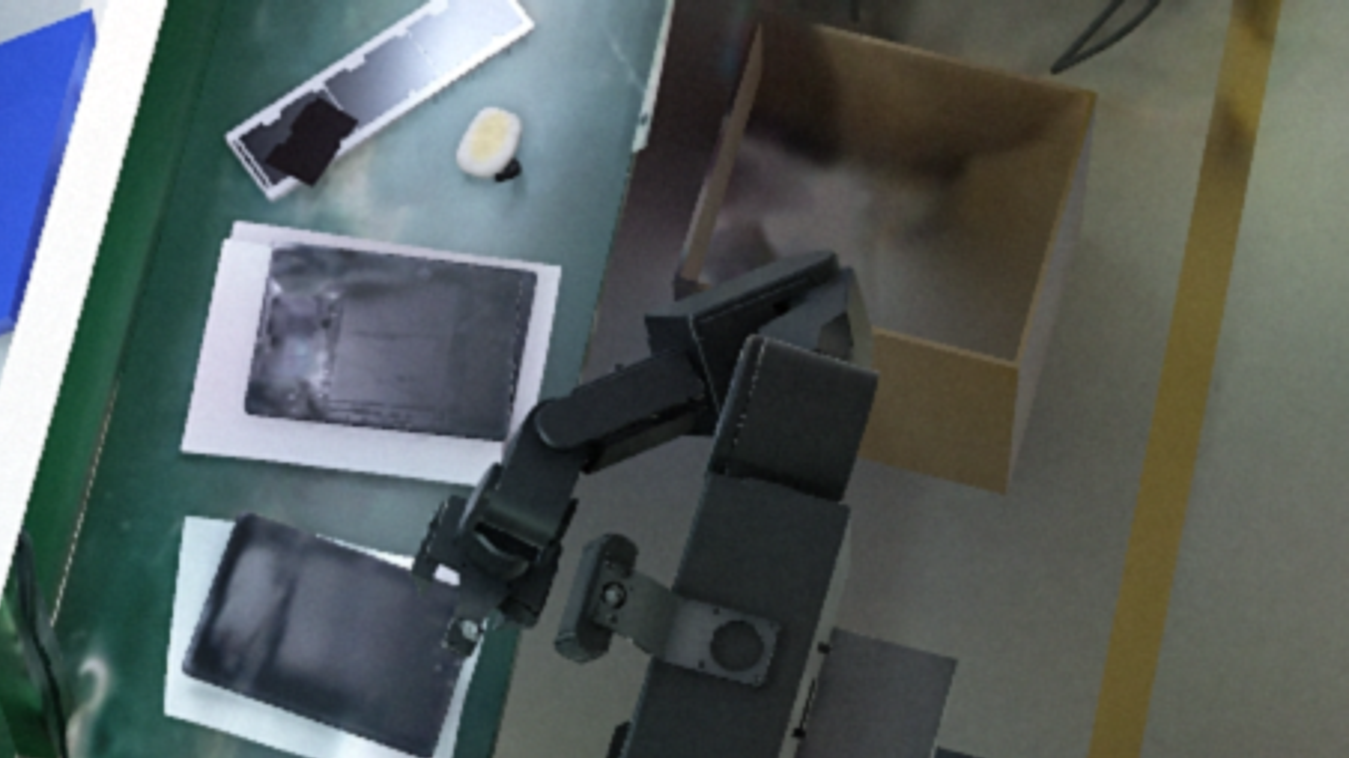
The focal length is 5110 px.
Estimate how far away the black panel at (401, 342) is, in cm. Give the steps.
Real size ~ 22.5 cm
Edge pixels: (256, 327), (515, 354)
Size in the image = sqrt((515 - 256)**2 + (354 - 327)**2) = 260 px
Distance from the camera = focal length * real size / size in the image = 5110 * 22.5 / 260 = 442.2 cm
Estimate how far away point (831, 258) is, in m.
4.18
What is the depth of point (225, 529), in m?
4.34
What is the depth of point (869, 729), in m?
3.84
